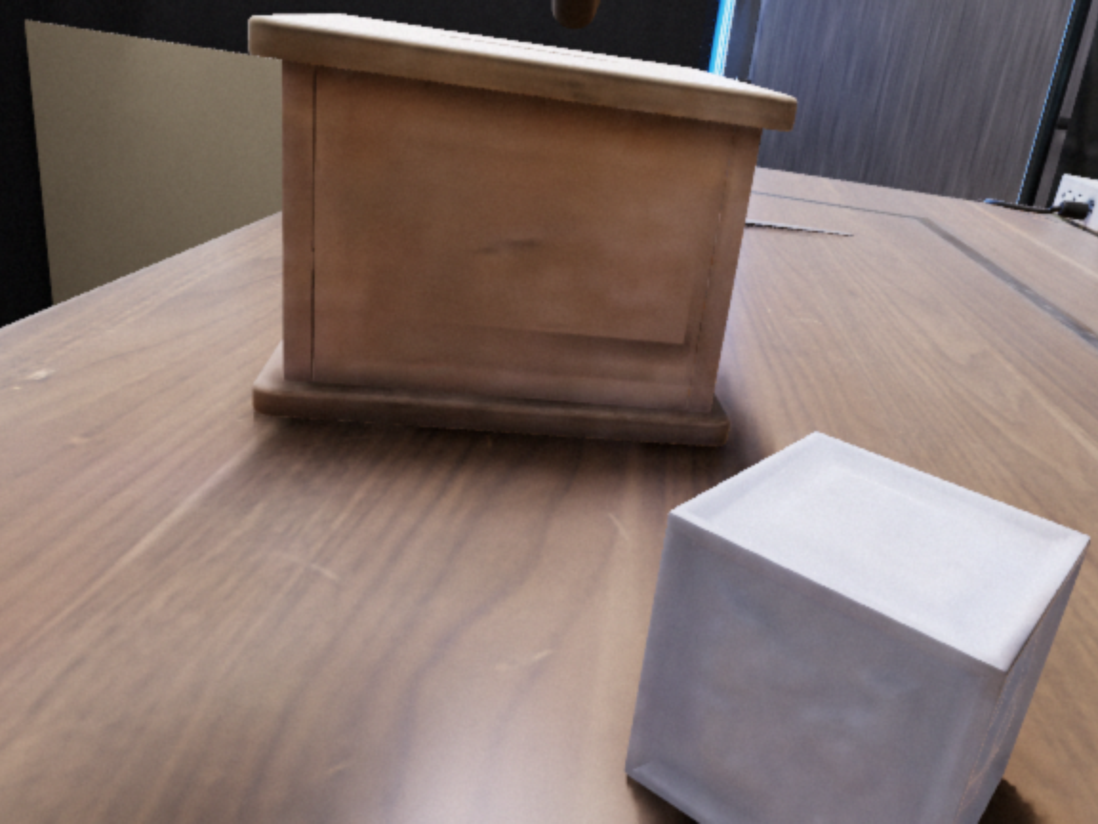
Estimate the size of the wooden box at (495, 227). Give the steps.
Actual size ≈ 13.4 cm
Edges: (282, 213), (741, 245)
Size in the image = √((741 − 282)² + (245 − 213)²) = 460 px
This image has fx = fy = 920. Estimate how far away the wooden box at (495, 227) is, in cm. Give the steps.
Distance from the camera = focal length × actual size / size in the image = 920 × 13.4 / 460 = 26.8 cm
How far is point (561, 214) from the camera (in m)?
0.273
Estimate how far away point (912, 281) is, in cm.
60.2
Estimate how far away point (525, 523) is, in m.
0.240
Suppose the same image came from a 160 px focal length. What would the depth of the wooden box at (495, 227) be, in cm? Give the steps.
Distance from the camera = focal length × actual size / size in the image = 160 × 13.4 / 460 = 4.7 cm
